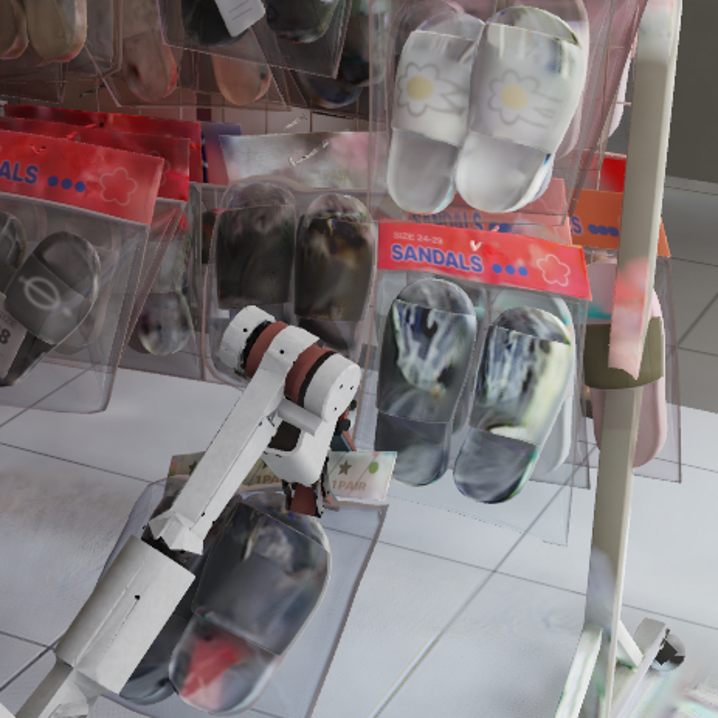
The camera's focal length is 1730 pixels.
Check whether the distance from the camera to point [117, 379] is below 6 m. yes
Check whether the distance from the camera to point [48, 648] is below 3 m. yes
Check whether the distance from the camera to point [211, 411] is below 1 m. no
